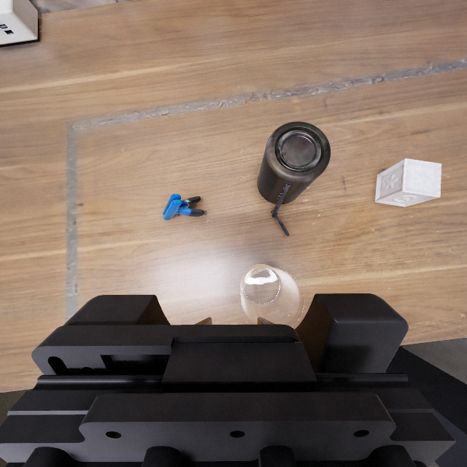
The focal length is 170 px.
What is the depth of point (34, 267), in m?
0.303
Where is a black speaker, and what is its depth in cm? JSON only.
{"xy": [279, 168], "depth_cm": 20.5}
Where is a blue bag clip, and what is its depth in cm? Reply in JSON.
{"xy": [174, 207], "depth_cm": 25.0}
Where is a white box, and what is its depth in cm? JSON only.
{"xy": [403, 178], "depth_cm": 25.1}
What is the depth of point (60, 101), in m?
0.342
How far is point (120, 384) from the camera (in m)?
0.037
